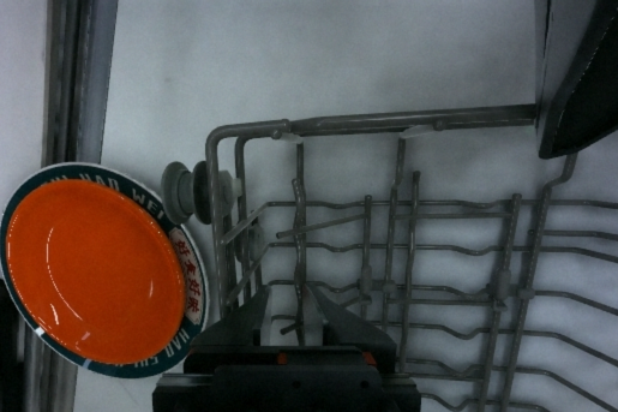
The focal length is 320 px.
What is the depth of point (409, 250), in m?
0.204
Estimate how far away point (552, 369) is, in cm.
22.0
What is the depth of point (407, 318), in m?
0.219
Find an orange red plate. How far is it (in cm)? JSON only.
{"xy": [95, 312], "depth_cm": 27.3}
